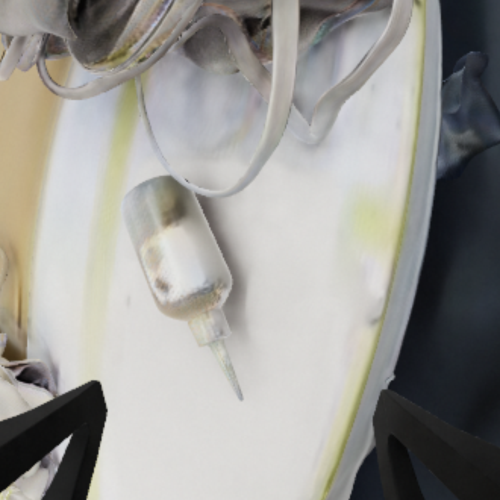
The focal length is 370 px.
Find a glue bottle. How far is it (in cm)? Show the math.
Position in the image: (162, 231)
Endpoints: (147, 180), (203, 313)
Apparent size = sqrt((203 - 147)**2 + (313 - 180)**2) = 144 px
Physical size ~ 10.5 cm
Distance from the camera = focal length * physical size / apparent size = 370 * 10.5 / 144 = 27.0 cm
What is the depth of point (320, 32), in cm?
23.4
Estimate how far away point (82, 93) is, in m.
0.203
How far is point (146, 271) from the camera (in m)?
0.260
